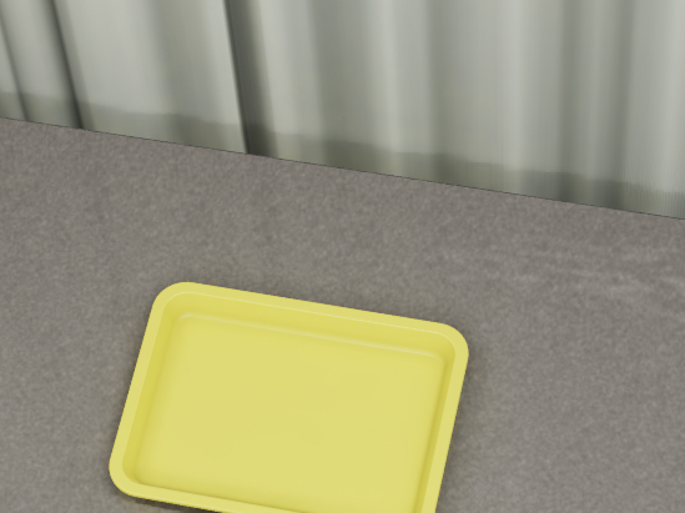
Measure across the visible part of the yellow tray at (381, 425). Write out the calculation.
Physical span ≈ 39.9 cm
Edge pixels: (131, 384), (451, 437)
Span in pixels = √((451 − 131)² + (437 − 384)²) = 324 px
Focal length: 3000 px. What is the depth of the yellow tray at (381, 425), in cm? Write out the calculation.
Distance from the camera = focal length × physical span / span in pixels = 3000 × 39.9 / 324 = 369.4 cm
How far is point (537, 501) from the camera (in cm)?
359.7
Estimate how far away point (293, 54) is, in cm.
378.8
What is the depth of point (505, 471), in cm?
362.1
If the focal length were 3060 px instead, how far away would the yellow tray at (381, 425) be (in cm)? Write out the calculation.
Distance from the camera = focal length × physical span / span in pixels = 3060 × 39.9 / 324 = 376.8 cm
